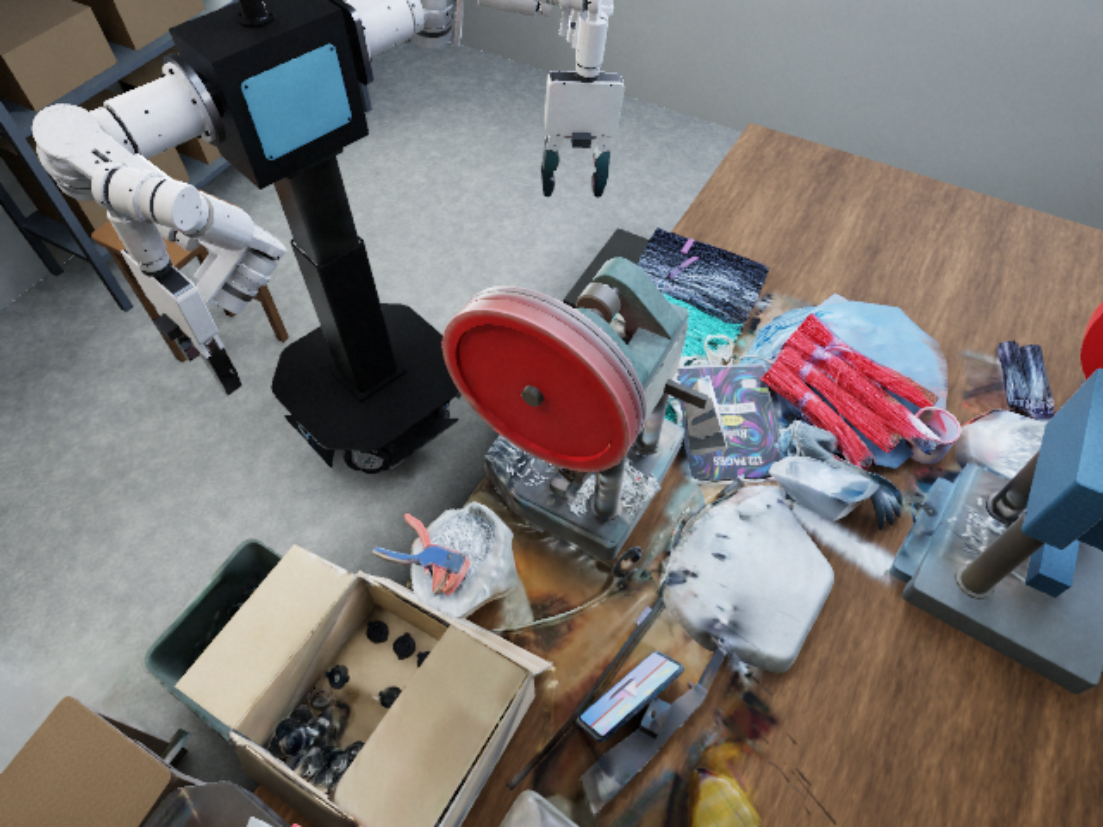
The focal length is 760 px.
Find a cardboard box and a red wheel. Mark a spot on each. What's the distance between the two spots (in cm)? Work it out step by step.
Cardboard box: at (331, 607), depth: about 116.6 cm
Red wheel: at (550, 357), depth: about 93.1 cm
Difference in the image plane: about 49.6 cm
Depth difference = 116.6 - 93.1 = 23.5 cm
Straight-line distance = sqrt(difference in the image plane^2 + depth difference^2) = sqrt(49.6^2 + 23.5^2) = 54.9 cm
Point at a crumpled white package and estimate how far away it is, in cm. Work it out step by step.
Location: (831, 486)
Edge pixels: (775, 463), (858, 504)
Size in pixels = sqrt((858 - 775)^2 + (504 - 463)^2) = 93 px
Actual size: about 15.9 cm
Distance from the camera = focal length * actual size / size in pixels = 760 * 15.9 / 93 = 129.9 cm
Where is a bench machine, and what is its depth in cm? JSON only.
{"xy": [638, 316], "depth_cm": 112.9}
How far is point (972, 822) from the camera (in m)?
1.122
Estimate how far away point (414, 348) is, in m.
2.407
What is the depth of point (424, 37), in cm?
174.9
